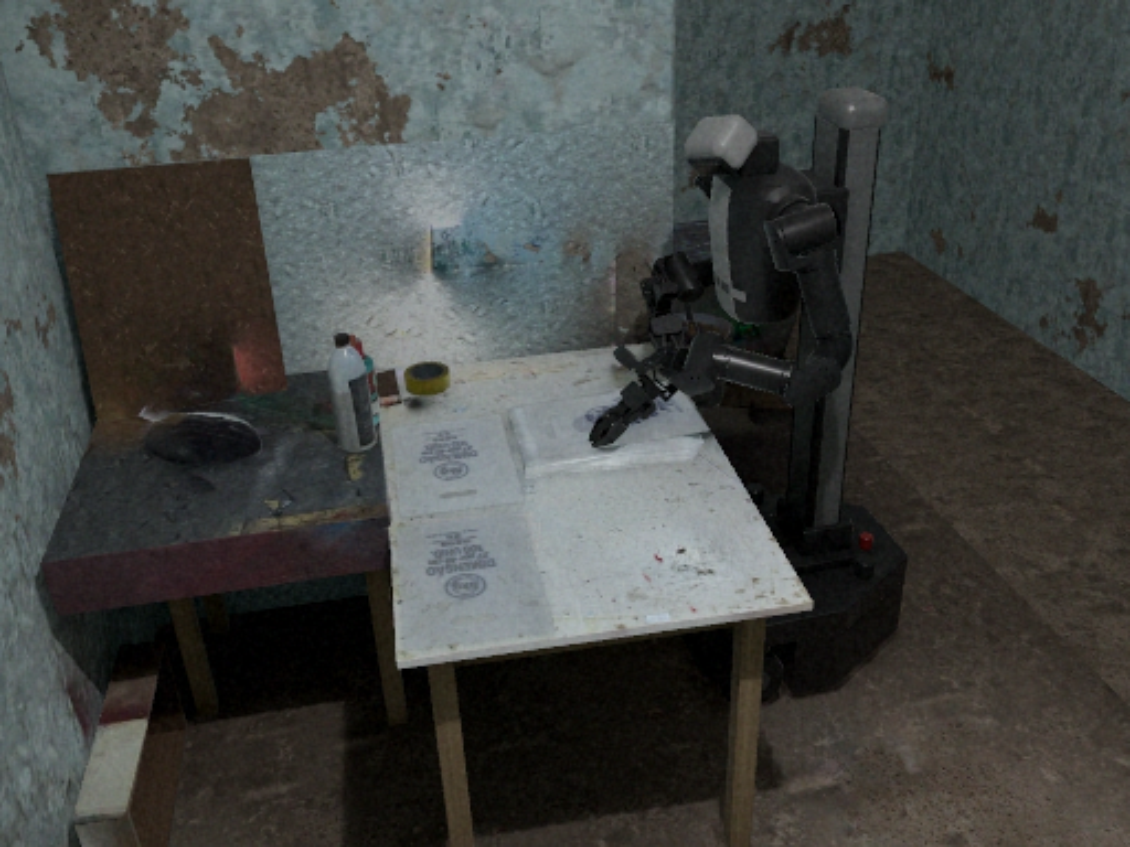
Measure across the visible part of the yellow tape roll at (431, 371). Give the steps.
Actual size: about 11.8 cm
Edges: (404, 379), (449, 379)
Size in pixels = 449 - 404 = 45 px
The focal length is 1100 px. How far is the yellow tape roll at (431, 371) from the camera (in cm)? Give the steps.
Distance = focal length * actual size / size in pixels = 1100 * 11.8 / 45 = 288.4 cm
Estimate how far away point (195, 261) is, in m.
2.71
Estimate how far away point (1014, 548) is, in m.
3.46
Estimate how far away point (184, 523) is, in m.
2.34
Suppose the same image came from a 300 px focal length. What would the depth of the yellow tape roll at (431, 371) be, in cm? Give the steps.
Distance = focal length * actual size / size in pixels = 300 * 11.8 / 45 = 78.7 cm
